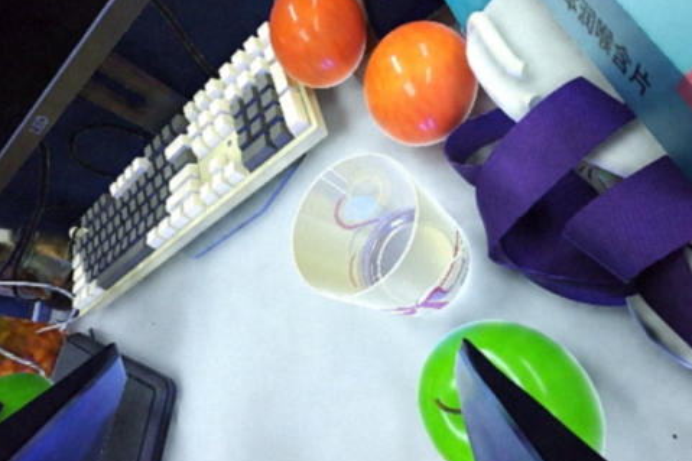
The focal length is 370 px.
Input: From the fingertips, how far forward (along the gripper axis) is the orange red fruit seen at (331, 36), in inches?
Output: 9.1 in
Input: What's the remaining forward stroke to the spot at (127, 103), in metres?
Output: 0.375 m
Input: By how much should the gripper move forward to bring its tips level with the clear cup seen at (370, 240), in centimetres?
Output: 16.0 cm
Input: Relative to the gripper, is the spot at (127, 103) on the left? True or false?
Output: true
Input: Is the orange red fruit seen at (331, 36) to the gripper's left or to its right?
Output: right
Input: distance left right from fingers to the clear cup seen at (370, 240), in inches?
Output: 1.6 in right
